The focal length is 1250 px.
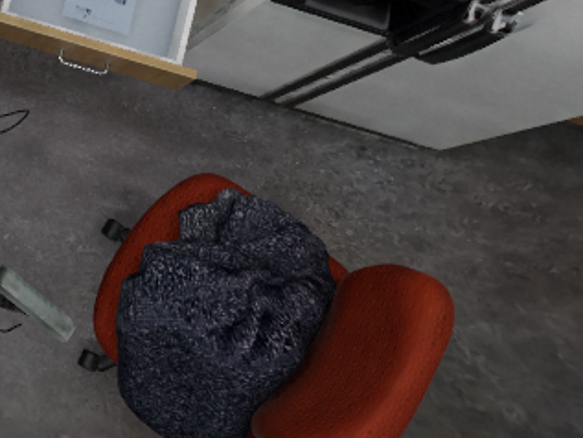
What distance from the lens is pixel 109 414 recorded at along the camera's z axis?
3.323m

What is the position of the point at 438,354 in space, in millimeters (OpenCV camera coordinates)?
(294, 270, 2611)

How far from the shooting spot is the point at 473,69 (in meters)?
2.714

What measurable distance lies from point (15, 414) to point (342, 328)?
38.17 inches

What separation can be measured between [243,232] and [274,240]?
8.0 centimetres

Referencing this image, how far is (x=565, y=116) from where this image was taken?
2.939 meters

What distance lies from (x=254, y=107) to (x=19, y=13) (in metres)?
1.056

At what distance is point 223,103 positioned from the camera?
11.395 feet

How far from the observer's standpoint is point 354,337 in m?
2.757

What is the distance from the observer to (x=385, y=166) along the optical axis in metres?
3.635

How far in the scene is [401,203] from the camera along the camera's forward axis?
11.967ft

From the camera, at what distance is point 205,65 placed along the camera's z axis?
10.358 feet

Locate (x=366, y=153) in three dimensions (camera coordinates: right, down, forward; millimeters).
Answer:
(214, -188, 3617)

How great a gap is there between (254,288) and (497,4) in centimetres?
85.6
